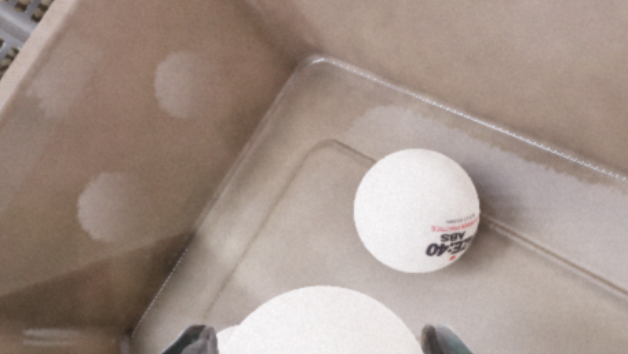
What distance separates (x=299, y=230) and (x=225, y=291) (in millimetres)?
42

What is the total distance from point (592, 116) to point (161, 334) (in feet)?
0.62

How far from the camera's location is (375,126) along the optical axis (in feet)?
0.67

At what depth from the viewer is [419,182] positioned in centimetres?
14.2

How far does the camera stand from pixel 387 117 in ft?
0.66

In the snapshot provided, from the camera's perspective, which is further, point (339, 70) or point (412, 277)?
point (339, 70)

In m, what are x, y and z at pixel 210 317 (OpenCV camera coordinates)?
(-0.044, 0.060, 0.209)

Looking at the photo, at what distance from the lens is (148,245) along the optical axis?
0.22m

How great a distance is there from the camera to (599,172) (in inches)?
6.07

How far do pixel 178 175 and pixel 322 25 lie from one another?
9.0 cm

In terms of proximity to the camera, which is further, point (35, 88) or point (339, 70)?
point (339, 70)

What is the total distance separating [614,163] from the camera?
0.15 metres

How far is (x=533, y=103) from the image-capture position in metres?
0.15

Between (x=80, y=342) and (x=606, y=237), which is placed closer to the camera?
(x=606, y=237)

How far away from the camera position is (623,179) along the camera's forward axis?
15.0cm

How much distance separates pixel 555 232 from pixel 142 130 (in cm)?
16.0

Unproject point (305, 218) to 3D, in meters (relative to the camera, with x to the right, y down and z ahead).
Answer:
(-0.004, 0.017, 0.203)
